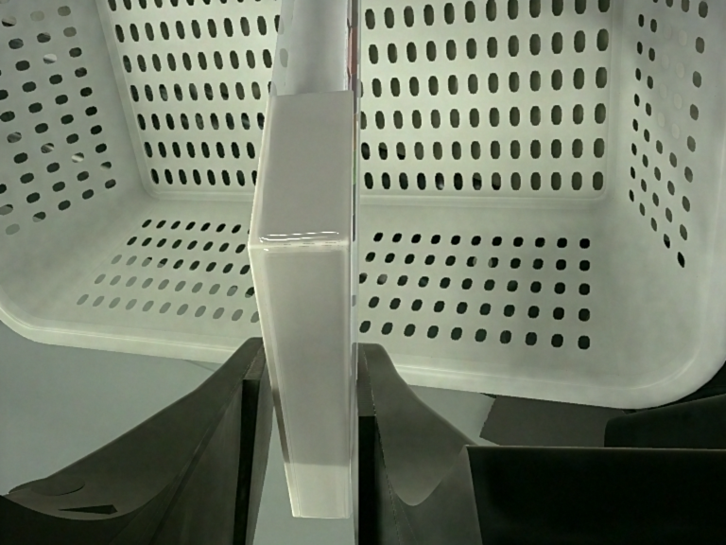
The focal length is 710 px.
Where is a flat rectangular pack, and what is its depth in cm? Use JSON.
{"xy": [319, 397], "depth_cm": 12.0}
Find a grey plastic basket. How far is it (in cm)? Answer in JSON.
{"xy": [657, 360], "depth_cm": 26.0}
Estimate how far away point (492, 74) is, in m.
0.336
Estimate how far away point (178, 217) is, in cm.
40.6
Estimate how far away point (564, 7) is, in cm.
30.9
